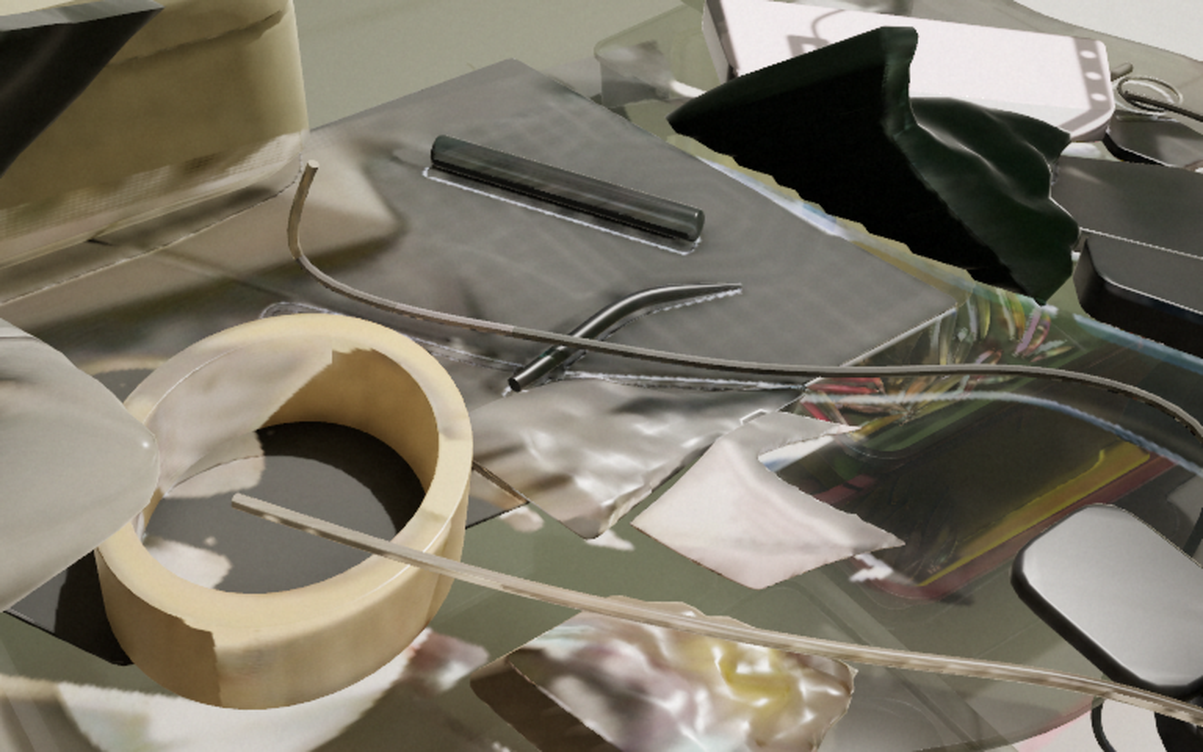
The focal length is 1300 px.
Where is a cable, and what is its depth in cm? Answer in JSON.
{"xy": [1069, 378], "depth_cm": 36.9}
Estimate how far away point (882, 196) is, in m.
0.426
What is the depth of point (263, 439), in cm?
34.7
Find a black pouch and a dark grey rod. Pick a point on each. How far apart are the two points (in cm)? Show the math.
Black pouch: pixel (818, 108), depth ≈ 42.9 cm
Dark grey rod: pixel (639, 207), depth ≈ 41.9 cm
Gap across the image ≈ 6.8 cm
Depth gap = 42.9 - 41.9 = 1.0 cm
Total distance = √(gap across the image² + depth gap²) = √(6.8² + 1.0²) = 6.9 cm
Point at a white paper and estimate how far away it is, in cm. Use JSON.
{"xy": [726, 520], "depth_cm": 32.8}
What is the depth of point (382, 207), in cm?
42.7
